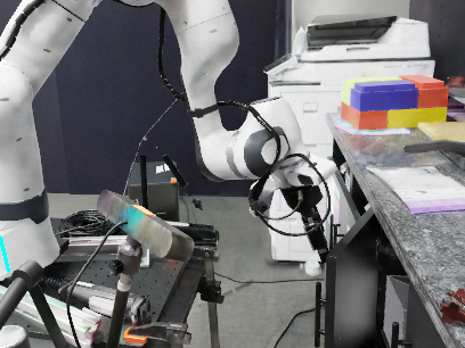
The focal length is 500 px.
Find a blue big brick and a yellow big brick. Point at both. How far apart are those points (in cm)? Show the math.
Blue big brick: pixel (362, 102), depth: about 166.3 cm
Yellow big brick: pixel (401, 121), depth: about 167.7 cm
Difference across the image: about 14.7 cm
Depth difference = 167.7 - 166.3 = 1.4 cm
Total distance = sqrt(difference across the image^2 + depth difference^2) = sqrt(14.7^2 + 1.4^2) = 14.8 cm
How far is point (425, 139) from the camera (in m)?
1.56
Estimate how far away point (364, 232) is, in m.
1.11
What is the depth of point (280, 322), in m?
2.10
